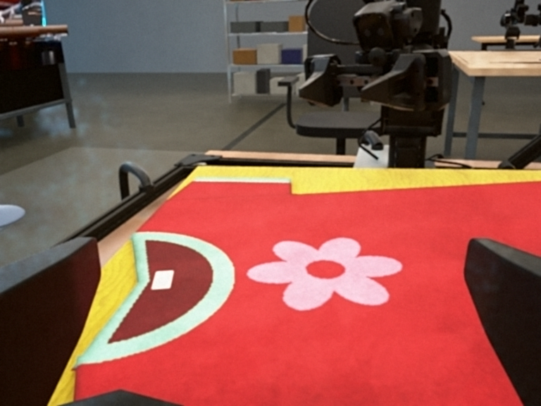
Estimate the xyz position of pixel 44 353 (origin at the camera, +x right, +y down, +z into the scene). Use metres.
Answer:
(-0.039, 0.026, 0.085)

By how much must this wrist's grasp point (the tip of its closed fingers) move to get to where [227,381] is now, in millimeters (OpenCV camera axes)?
(-23, 72, 122)

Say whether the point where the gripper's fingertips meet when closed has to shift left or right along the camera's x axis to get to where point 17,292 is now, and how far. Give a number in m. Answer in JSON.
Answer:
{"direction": "left", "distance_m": 0.042}

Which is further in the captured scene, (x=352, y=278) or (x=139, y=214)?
(x=139, y=214)

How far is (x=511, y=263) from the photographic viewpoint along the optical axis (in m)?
0.087

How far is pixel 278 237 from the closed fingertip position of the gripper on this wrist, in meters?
0.275

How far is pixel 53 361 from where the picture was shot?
8.7 cm

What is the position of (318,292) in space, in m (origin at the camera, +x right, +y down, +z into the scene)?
(0.030, 0.056, 0.304)

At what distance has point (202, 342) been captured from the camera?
260 millimetres

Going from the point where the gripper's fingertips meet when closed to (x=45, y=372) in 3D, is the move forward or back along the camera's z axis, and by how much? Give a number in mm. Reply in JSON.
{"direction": "back", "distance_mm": 23}

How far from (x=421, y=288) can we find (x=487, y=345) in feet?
0.196

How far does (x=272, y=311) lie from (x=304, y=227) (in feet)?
0.412

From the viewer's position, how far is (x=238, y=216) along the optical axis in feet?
1.398

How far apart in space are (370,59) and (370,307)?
1.197 ft

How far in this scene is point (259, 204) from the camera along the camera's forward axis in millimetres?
451

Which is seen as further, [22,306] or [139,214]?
[139,214]

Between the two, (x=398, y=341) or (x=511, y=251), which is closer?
(x=511, y=251)

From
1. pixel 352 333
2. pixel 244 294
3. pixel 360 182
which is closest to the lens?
pixel 352 333

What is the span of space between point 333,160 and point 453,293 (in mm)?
619

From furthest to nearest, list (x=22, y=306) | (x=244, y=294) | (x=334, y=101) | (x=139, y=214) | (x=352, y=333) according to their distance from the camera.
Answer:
(x=139, y=214), (x=334, y=101), (x=244, y=294), (x=352, y=333), (x=22, y=306)

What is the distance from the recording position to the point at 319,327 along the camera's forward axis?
0.269 metres

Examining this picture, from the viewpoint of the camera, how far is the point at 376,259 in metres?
0.344

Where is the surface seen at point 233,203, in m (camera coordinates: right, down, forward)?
(-0.035, 0.000, 0.456)

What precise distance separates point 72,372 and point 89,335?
0.101 ft

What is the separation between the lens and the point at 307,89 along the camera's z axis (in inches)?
21.92

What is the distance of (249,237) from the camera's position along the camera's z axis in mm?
383

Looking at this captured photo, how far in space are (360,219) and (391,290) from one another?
115mm
